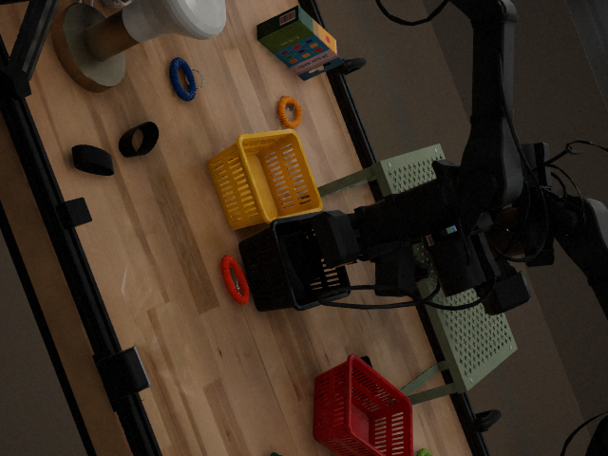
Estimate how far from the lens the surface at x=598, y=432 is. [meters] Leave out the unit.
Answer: 1.41
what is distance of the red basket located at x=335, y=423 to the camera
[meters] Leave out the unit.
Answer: 1.50
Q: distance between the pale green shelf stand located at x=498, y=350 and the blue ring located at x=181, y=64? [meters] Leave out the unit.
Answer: 0.61
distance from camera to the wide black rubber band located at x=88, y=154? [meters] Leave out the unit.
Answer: 1.29
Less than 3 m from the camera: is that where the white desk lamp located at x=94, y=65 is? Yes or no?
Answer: yes
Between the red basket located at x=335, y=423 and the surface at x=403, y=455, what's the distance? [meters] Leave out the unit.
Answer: 0.14
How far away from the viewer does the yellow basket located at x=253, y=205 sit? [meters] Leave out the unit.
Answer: 1.48
